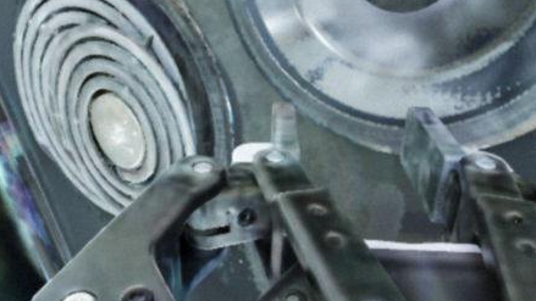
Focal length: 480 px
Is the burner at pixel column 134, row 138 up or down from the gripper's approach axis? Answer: Down.
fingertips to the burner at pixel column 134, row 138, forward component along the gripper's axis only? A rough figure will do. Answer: Roughly 0.12 m.
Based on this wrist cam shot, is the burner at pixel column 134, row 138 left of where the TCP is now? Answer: yep
